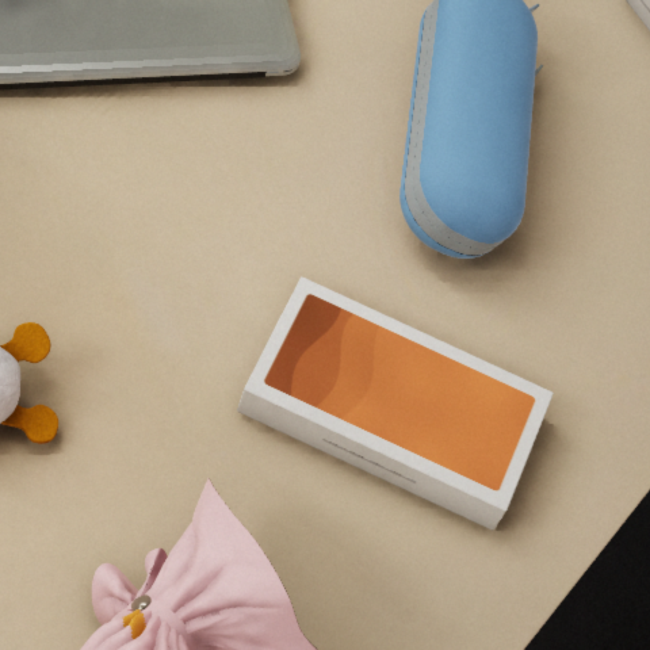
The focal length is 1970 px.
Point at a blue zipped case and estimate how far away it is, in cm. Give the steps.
Location: (477, 94)
Endpoints: (409, 119), (530, 134)
Apparent size = √((530 − 409)² + (134 − 119)²) = 122 px
Actual size ≈ 7.8 cm
Distance from the camera = focal length × actual size / apparent size = 1970 × 7.8 / 122 = 126.0 cm
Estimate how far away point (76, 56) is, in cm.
125.6
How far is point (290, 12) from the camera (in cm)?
131.4
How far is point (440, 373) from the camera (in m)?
1.174
